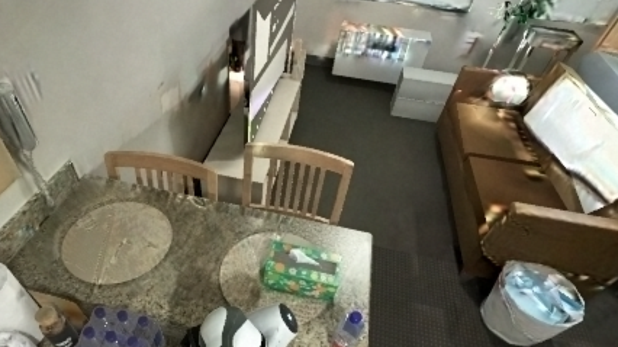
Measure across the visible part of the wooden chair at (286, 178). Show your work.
Real span ≈ 46.2 cm
Endpoints: (243, 170), (346, 191)
Apparent span = √((346 - 243)² + (191 - 170)²) = 105 px
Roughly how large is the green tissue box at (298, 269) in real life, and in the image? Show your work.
Real span ≈ 22.5 cm
Endpoints: (267, 263), (339, 278)
Apparent span = √((339 - 267)² + (278 - 263)²) = 74 px
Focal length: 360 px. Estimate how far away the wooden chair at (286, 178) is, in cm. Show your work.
Distance from the camera = focal length · real span / apparent span = 360 · 46.2 / 105 = 158.4 cm
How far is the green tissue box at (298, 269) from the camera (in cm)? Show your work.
Distance from the camera = focal length · real span / apparent span = 360 · 22.5 / 74 = 109.5 cm
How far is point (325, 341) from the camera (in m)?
1.06
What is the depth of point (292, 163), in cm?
158.7
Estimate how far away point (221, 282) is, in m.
1.18
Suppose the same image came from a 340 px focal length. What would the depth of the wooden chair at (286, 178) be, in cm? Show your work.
Distance from the camera = focal length · real span / apparent span = 340 · 46.2 / 105 = 149.6 cm
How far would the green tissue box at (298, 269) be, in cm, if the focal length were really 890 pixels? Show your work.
Distance from the camera = focal length · real span / apparent span = 890 · 22.5 / 74 = 270.6 cm
